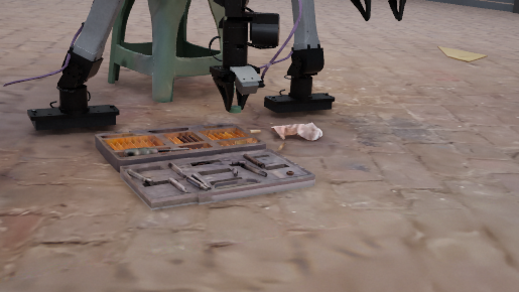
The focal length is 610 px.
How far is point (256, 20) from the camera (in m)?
1.34
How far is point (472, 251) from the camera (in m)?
0.98
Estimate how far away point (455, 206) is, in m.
1.16
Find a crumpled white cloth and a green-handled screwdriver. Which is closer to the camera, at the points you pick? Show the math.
Crumpled white cloth: pixel (304, 130), depth ≈ 149.6 cm
Green-handled screwdriver: pixel (147, 150), depth ≈ 124.2 cm
Depths: 124.2 < 149.6
Closer to the camera: green-handled screwdriver
